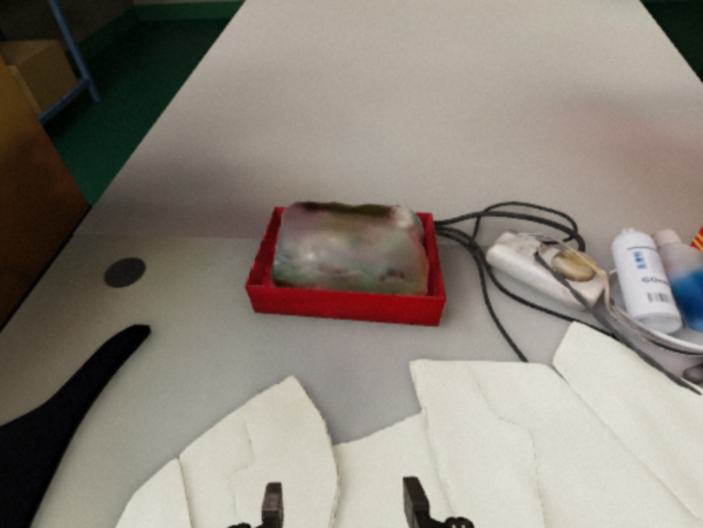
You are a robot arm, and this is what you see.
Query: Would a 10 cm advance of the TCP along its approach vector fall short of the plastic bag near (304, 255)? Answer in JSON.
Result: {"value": true}
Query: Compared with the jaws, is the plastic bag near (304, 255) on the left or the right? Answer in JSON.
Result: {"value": "left"}
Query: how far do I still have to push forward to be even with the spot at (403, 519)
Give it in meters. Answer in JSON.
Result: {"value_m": 0.104}
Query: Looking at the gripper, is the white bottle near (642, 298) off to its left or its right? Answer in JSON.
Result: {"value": "right"}
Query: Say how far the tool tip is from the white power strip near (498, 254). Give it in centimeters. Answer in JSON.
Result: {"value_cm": 36.8}
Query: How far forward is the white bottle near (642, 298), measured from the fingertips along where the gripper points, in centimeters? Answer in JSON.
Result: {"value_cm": 22.2}
